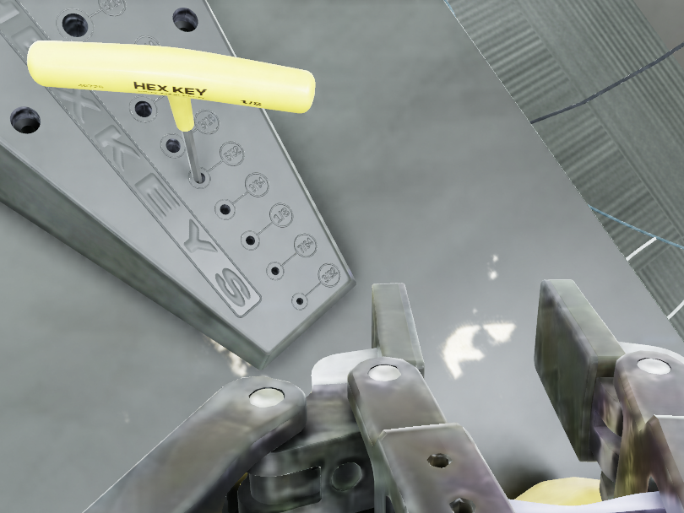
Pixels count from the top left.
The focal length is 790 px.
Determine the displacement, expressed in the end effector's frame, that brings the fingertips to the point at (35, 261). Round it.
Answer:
15 centimetres left / 4 centimetres down / 15 centimetres forward
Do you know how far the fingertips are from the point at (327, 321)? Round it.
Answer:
18 centimetres
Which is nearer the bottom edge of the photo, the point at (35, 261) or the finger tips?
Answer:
the finger tips
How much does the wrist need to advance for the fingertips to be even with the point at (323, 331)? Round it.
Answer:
15 centimetres
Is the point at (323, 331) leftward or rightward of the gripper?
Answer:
left
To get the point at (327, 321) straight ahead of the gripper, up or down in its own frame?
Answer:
down
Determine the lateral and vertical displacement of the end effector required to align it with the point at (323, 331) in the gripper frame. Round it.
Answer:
3 centimetres left / 8 centimetres down
